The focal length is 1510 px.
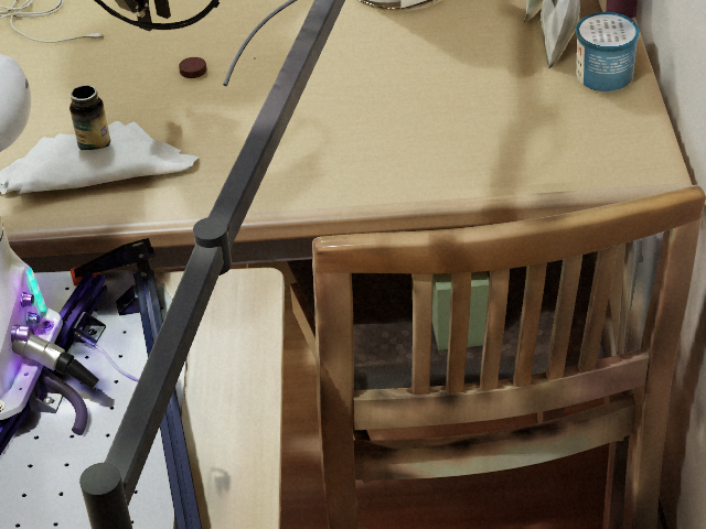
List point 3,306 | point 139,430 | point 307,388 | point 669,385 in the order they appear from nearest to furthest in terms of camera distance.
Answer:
point 139,430
point 3,306
point 669,385
point 307,388

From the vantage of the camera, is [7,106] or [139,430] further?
[7,106]

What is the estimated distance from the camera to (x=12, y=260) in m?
1.69

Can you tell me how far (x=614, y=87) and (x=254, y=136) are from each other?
906 millimetres

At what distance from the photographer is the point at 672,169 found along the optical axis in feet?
6.50

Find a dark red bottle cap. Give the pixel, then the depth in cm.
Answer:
(199, 66), 220.2 cm

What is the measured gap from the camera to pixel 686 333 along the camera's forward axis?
215.4 cm

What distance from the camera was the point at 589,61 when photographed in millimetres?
2093

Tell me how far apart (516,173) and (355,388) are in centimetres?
39.5

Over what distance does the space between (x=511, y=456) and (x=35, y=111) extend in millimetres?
836

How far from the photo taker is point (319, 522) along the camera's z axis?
2543 mm

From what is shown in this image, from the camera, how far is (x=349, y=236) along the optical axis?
1.76m

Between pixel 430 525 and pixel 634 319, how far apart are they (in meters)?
0.61

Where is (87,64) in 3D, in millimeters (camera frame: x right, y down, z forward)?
(-394, -298, 2243)

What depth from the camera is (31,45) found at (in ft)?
7.51

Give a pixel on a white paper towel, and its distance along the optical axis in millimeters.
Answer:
[61,161], 2027 millimeters

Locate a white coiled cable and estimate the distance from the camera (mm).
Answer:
(100, 35), 2292 mm

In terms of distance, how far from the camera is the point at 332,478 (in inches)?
83.12

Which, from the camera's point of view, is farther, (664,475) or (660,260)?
(664,475)

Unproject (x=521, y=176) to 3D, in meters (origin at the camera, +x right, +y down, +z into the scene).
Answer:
(0.222, -0.116, 1.988)

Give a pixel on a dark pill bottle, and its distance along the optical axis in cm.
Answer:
(96, 119), 202.3 cm
